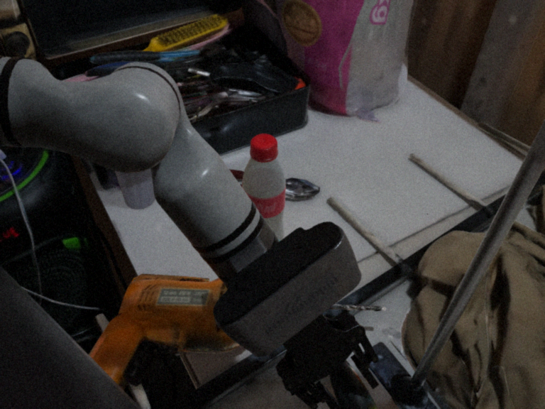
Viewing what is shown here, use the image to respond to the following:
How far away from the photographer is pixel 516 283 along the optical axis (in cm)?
54.1

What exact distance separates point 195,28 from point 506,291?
648 millimetres

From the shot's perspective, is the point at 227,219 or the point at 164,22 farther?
the point at 164,22

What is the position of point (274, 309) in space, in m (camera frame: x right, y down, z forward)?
(0.002, 0.065, 0.307)

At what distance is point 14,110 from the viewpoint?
12.06 inches

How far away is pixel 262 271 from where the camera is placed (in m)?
0.324

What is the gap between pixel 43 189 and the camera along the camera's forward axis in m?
0.698

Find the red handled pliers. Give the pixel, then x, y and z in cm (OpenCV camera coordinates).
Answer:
[300,190], at (4.0, -2.0, 71.4)

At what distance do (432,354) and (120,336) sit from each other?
305 millimetres

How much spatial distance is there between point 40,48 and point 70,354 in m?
0.907

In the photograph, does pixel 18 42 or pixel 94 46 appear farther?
pixel 94 46

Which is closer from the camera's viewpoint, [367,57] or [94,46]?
[367,57]

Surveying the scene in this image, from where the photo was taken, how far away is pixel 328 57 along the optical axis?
2.544ft

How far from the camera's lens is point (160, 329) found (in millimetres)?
511

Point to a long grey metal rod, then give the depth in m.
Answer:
[504, 219], 0.321 m

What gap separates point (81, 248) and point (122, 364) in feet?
1.148

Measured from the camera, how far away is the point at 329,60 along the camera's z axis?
77.7 cm

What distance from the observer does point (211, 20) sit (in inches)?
34.82

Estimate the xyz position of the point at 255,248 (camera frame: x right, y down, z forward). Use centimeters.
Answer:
(-1.2, 3.2, 35.8)
